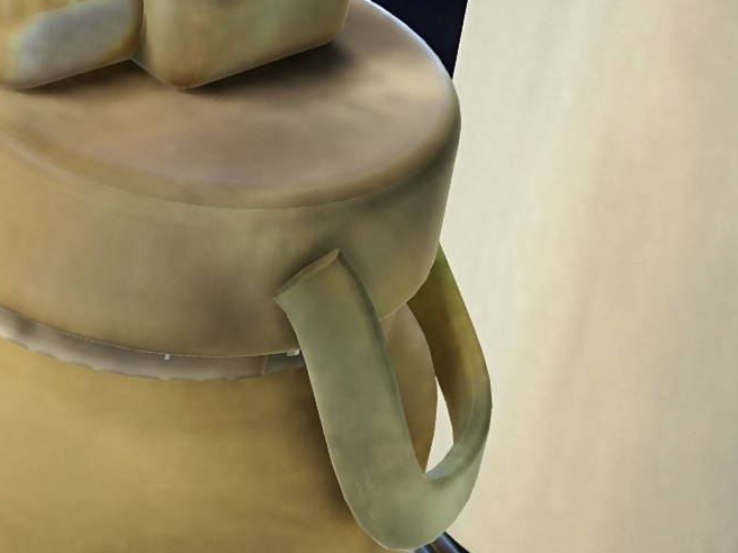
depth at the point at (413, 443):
22.3 inches
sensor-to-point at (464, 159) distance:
30.6 inches
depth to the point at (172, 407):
21.3 inches
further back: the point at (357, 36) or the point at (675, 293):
the point at (675, 293)
